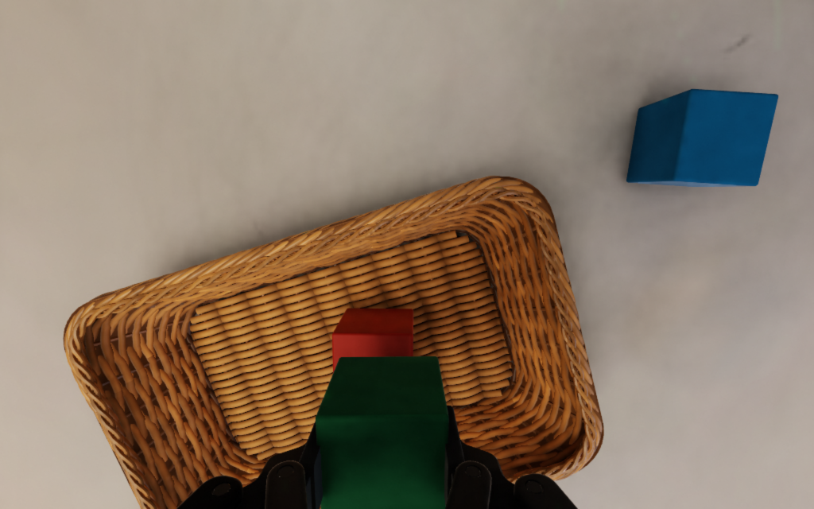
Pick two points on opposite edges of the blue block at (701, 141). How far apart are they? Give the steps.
Actual size ≈ 5.6 cm
Edges: (699, 186), (705, 90)
Size in the image = √((705 - 699)² + (186 - 90)²) = 96 px
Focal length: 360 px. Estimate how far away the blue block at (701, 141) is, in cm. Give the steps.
Depth = focal length · actual size / size in the image = 360 · 5.6 / 96 = 21.0 cm
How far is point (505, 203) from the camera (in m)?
0.216
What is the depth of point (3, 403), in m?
0.299
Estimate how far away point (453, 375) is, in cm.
27.6
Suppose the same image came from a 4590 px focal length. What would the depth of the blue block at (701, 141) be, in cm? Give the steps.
Depth = focal length · actual size / size in the image = 4590 · 5.6 / 96 = 267.8 cm
